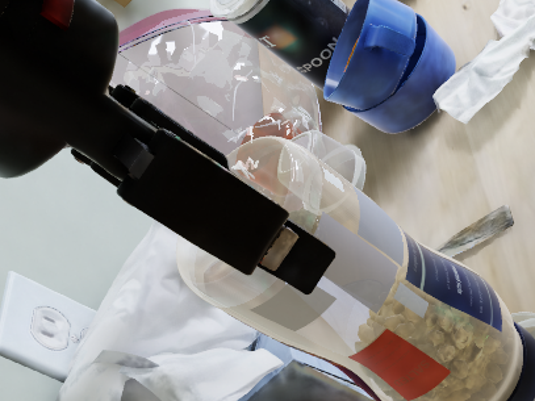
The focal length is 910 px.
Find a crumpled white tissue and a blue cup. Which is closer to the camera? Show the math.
Crumpled white tissue: pixel (118, 385), depth: about 55.7 cm
Blue cup: pixel (384, 55), depth: about 76.3 cm
Compare the depths: 55.7 < 76.3
Answer: crumpled white tissue
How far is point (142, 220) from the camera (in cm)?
78.5
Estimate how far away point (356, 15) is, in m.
0.85
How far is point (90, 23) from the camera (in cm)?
32.1
